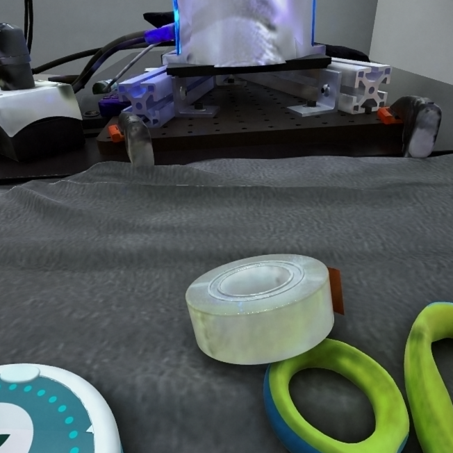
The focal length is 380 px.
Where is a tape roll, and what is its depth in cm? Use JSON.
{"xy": [261, 307], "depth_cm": 11.9}
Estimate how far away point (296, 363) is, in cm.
12.9
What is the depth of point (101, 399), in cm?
10.9
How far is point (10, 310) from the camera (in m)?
0.177
